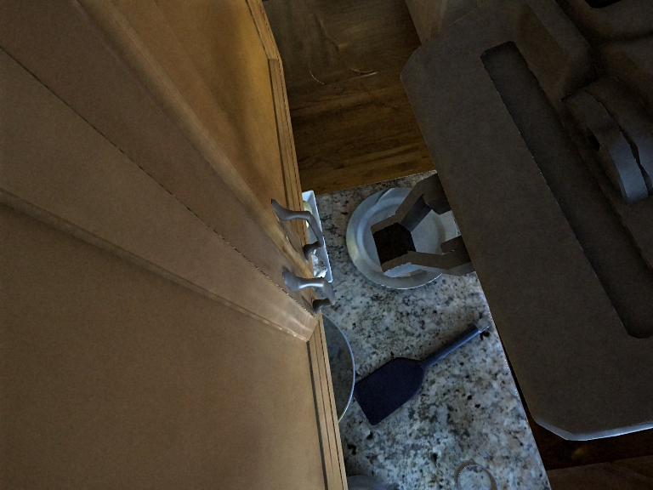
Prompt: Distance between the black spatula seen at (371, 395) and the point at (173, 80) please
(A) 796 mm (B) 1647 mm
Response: A

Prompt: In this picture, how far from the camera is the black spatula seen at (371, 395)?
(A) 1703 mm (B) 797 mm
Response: B

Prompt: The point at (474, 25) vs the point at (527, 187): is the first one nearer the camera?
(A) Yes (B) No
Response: B

